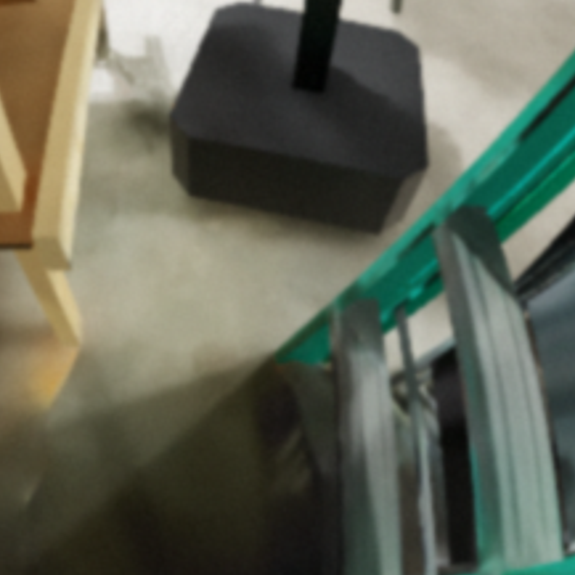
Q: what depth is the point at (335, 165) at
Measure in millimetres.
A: Looks like 1148 mm.
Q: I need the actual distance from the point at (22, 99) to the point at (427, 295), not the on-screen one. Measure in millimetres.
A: 777 mm or so.
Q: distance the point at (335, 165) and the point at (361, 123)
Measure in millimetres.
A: About 161 mm apart.
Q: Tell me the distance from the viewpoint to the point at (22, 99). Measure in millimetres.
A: About 805 mm.
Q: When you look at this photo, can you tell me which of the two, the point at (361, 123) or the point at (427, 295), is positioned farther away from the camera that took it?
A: The point at (361, 123).
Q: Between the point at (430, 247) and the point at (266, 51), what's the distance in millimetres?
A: Close to 809 mm.
